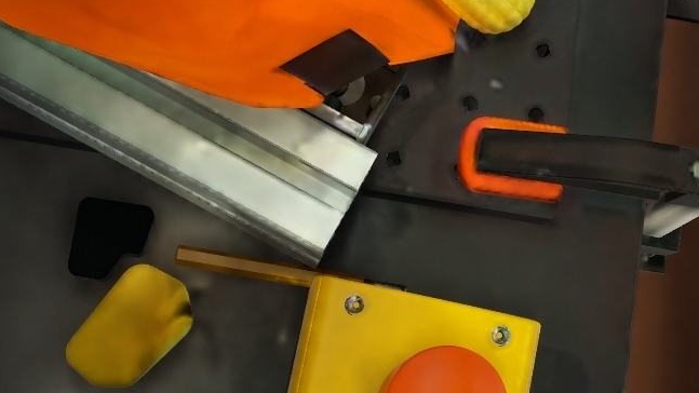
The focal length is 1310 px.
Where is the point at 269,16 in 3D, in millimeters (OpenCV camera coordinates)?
(-26, -59, 435)

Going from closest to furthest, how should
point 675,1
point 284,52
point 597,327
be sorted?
point 284,52
point 597,327
point 675,1

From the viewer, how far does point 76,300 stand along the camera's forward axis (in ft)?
1.547

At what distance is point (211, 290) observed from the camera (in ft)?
1.563

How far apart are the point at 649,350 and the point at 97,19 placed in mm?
881

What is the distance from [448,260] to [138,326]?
0.378 feet

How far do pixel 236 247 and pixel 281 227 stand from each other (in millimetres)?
55

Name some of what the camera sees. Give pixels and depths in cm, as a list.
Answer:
- black block (120, 230): 46.4 cm
- clamp (489, 150): 46.6 cm

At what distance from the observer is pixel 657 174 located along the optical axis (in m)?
0.452

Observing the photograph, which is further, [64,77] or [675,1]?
[675,1]

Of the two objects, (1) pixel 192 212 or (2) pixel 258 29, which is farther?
(1) pixel 192 212

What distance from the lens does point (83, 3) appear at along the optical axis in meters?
0.413

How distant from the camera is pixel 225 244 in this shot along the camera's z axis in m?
0.480

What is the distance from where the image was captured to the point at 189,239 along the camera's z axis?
47.9 centimetres

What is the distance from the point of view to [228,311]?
47.6cm

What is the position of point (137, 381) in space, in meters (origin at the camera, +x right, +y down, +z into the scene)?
(-0.075, 0.065, 0.468)

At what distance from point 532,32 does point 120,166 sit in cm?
16.0

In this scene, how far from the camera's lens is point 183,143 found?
0.430m
